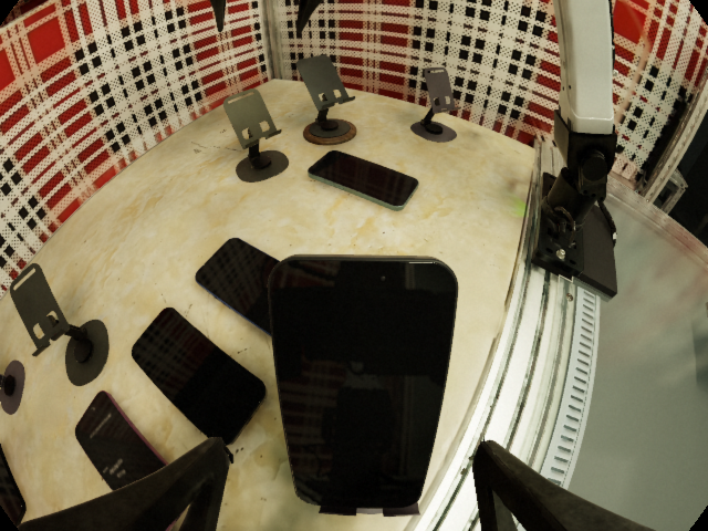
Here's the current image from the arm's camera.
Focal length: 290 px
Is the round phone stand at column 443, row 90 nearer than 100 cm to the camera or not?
Yes.
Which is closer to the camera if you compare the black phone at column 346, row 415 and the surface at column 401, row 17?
The black phone at column 346, row 415.
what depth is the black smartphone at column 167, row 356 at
23.3 cm.
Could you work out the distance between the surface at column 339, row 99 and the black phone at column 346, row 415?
46.2 cm.
